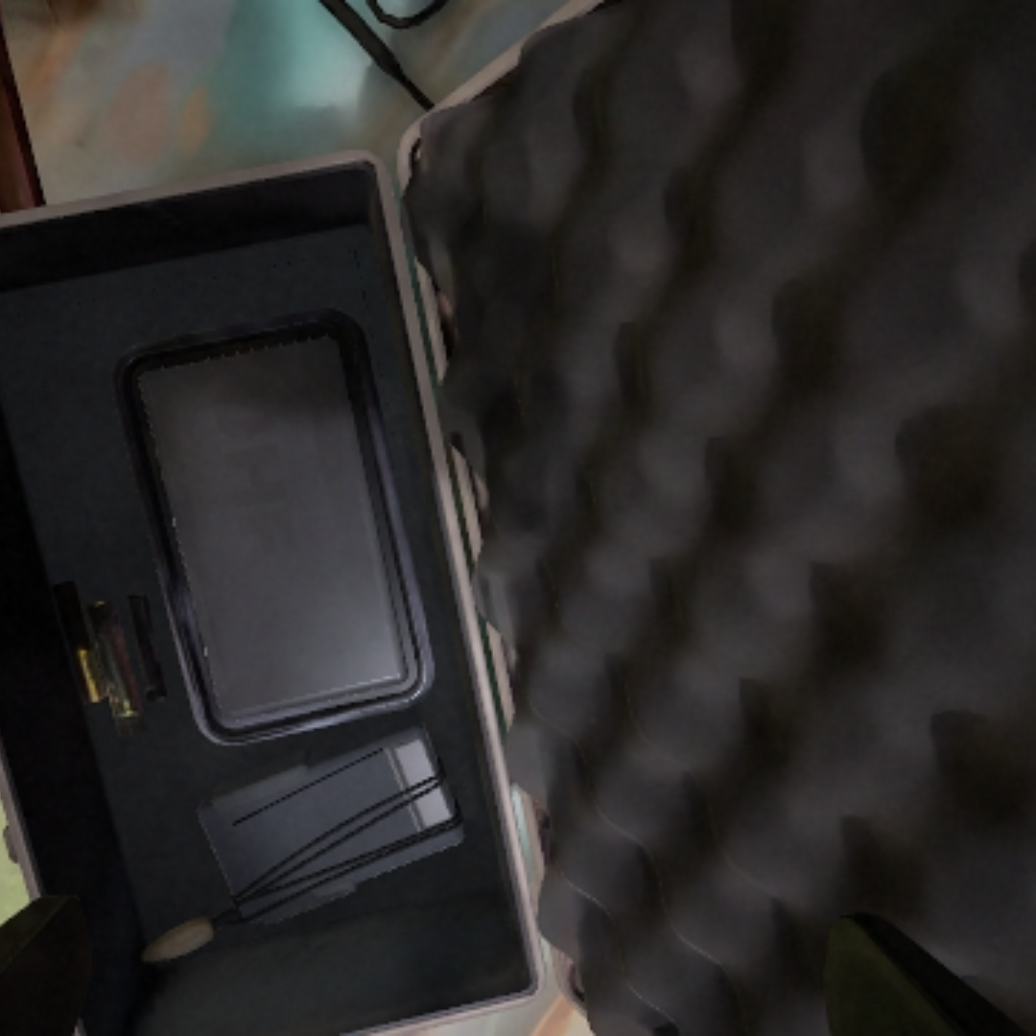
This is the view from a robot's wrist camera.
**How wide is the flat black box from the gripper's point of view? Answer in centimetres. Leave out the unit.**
8.7

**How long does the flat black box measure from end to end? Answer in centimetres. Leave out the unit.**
14.3

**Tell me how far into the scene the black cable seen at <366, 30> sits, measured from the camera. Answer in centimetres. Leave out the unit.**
25.4

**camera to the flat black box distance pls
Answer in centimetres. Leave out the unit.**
24.3

